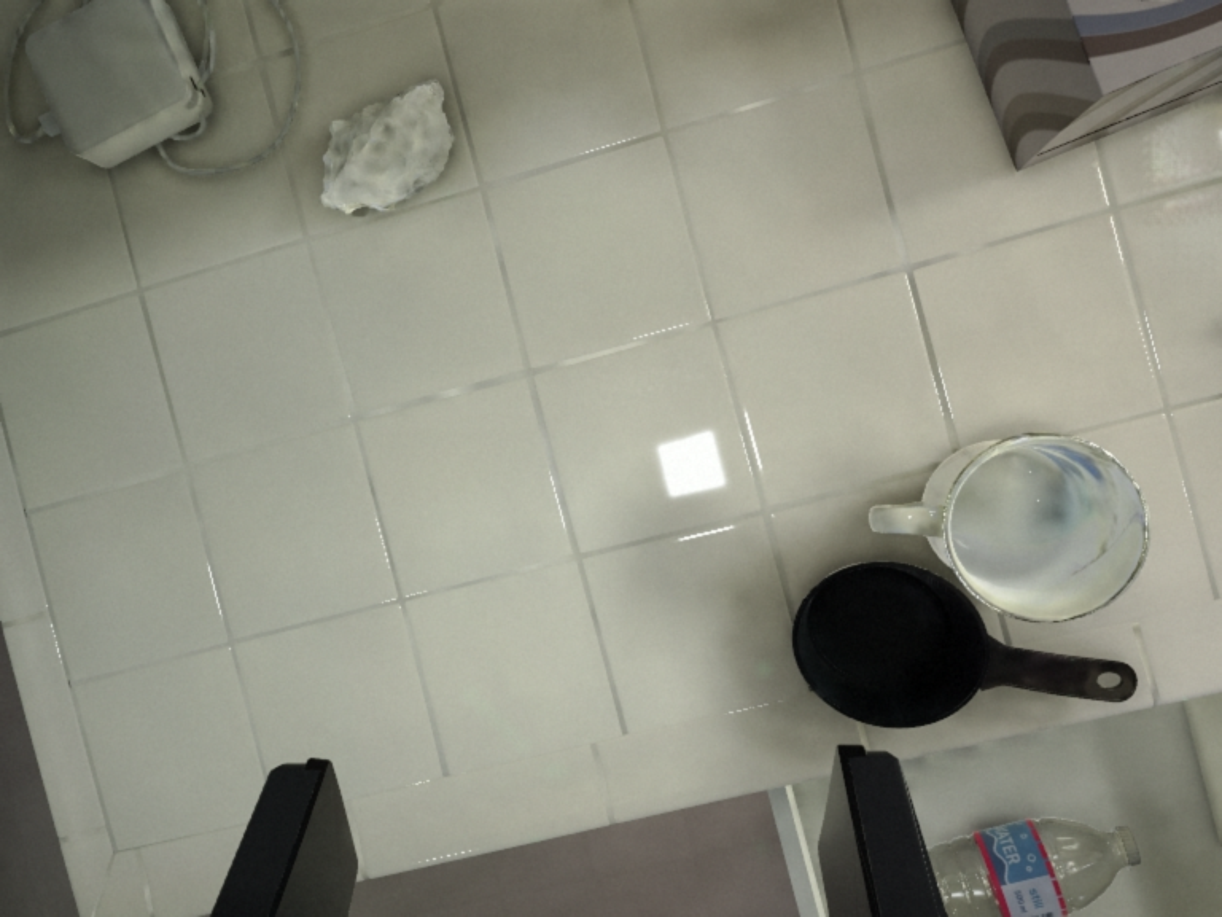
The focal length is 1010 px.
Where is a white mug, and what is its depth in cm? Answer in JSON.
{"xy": [1081, 522], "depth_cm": 52.5}
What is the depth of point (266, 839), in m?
0.11
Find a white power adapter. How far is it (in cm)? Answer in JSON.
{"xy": [105, 77], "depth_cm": 58.2}
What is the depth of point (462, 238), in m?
0.59
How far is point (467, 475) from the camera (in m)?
0.60
